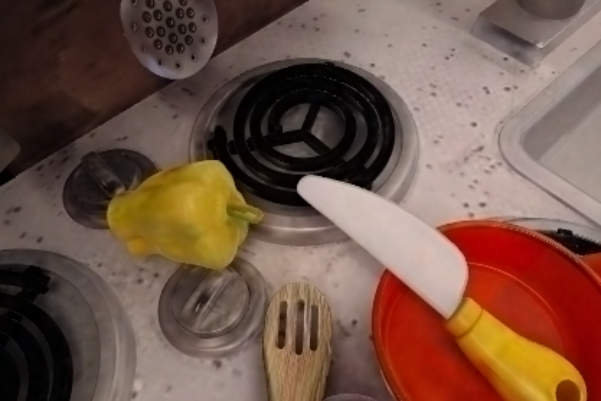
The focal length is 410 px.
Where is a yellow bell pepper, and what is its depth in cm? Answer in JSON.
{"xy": [177, 196], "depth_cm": 16.5}
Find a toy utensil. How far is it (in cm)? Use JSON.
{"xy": [551, 391], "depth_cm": 13.9}
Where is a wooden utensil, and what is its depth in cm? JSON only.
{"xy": [288, 384], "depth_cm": 17.2}
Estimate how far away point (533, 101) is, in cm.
25.3
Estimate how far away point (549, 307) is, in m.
0.171
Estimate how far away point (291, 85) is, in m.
0.244
